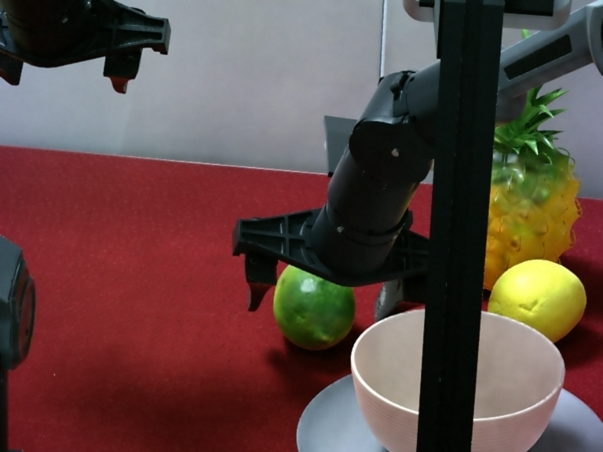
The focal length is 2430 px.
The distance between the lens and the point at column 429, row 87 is 5 feet.
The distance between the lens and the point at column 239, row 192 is 7 feet.
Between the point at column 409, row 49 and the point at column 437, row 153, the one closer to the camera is the point at column 437, row 153.
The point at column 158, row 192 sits 7 feet from the camera.
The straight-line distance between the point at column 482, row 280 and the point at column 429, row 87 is 1 foot.
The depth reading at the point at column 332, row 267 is 6 feet.
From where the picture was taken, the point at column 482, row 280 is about 4 feet away.
